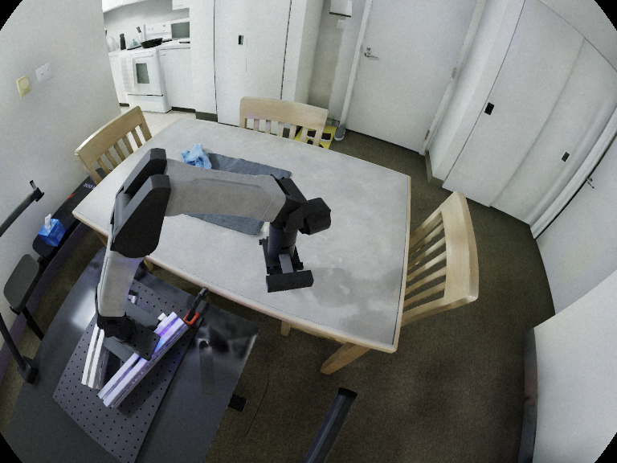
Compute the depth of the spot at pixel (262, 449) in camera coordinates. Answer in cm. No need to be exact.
88 centimetres.
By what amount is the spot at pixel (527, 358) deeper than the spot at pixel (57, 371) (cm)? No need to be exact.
83 centimetres.
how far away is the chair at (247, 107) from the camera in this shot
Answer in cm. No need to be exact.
109 centimetres.
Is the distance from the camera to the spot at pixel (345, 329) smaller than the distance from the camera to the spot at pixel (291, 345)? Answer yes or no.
Yes.
